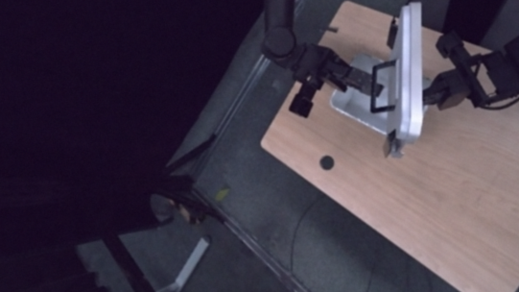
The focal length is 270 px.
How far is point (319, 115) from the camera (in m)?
0.927
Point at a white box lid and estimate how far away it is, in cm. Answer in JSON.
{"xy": [408, 85], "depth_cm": 41.1}
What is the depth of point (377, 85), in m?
0.560
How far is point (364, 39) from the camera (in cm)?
91.0
